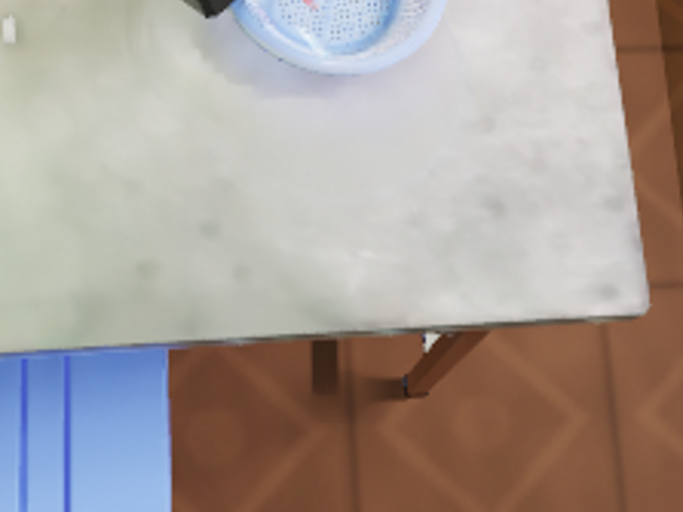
Input: Say how far point (614, 237) is from point (203, 246). I need it in inches. Number only.
Output: 13.4
Input: How far is point (271, 237) from me, looking through this camera, in inches? Number only.
Output: 35.5
Input: Tell me how far into the scene point (274, 22) sits, measured from the camera. I need it in inches. Number only.
Output: 37.2
Input: Depth to point (433, 228), please. I need it in inches. Number only.
Output: 35.9
